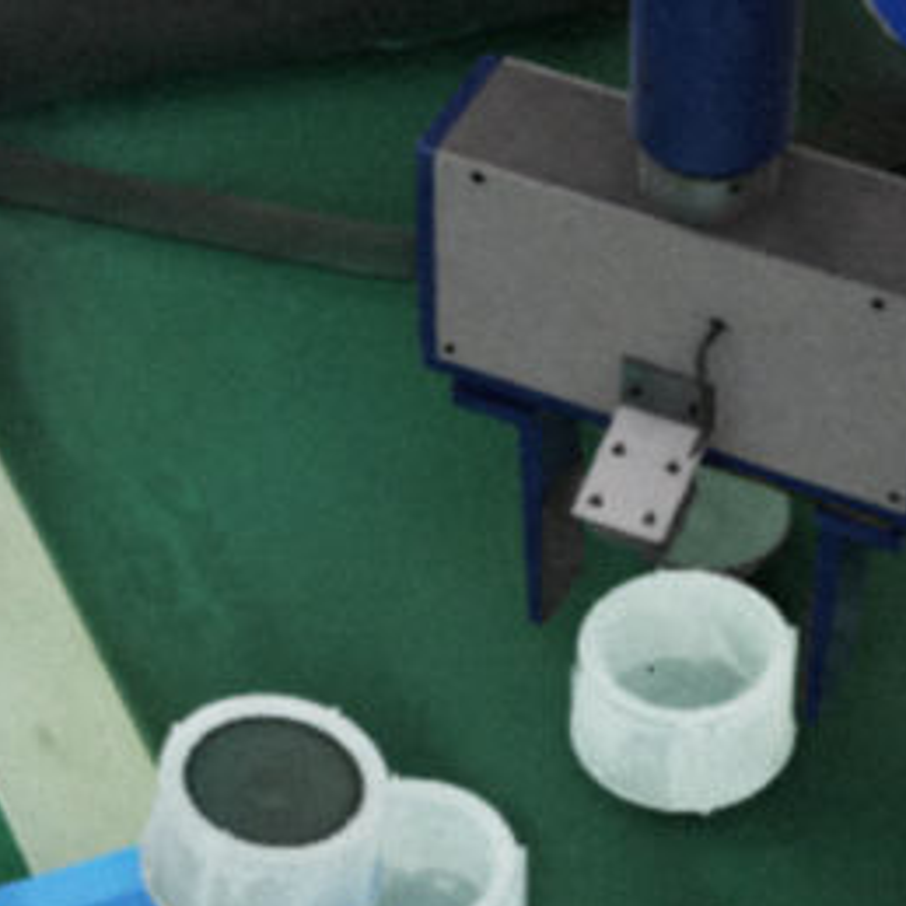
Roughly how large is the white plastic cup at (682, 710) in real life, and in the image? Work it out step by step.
True size ≈ 7.3 cm
Opposite edges: (676, 811), (692, 570)
Size in pixels = sqrt((692 - 676)^2 + (811 - 570)^2) = 242 px
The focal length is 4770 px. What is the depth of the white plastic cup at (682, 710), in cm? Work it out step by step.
Distance from the camera = focal length * true size / size in pixels = 4770 * 7.3 / 242 = 143.9 cm
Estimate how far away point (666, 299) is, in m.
1.279
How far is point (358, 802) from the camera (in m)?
1.284
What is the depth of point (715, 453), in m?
1.313
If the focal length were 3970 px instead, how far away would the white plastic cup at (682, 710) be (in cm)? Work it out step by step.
Distance from the camera = focal length * true size / size in pixels = 3970 * 7.3 / 242 = 119.8 cm
